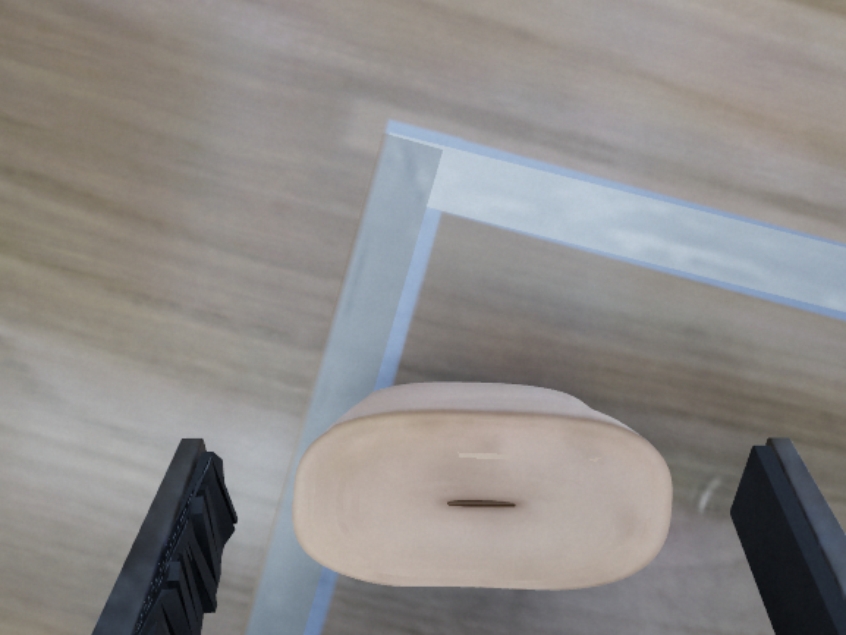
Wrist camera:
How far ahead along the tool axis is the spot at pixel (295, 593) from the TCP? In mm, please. approximately 24 millimetres
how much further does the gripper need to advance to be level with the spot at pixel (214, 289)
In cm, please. approximately 7.1 centimetres
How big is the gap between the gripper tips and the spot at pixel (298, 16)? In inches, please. approximately 5.2 inches
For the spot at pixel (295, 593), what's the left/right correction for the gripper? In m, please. left: 0.048 metres
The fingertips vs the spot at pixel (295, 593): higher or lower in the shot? higher
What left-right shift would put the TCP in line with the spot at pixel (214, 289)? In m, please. left: 0.068 metres
